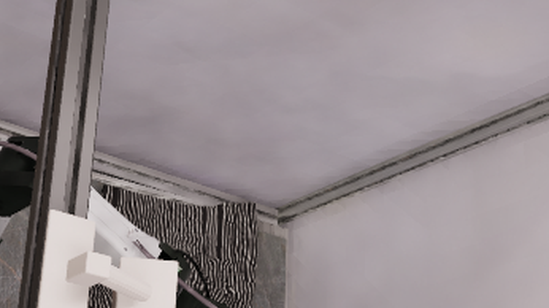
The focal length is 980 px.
Tell me the distance between the camera and point [514, 127].
A: 5.58m
B: 3.78m
C: 1.74m
D: 2.57m
Answer: C
Tell me the distance between the camera and point [70, 107].
A: 1.00m
B: 0.67m
Answer: B
Tell me the distance between the camera and point [176, 245].
A: 1.90m
B: 2.79m
Answer: A
Tell me the distance between the camera and point [65, 191].
A: 1.20m
B: 0.65m
Answer: B
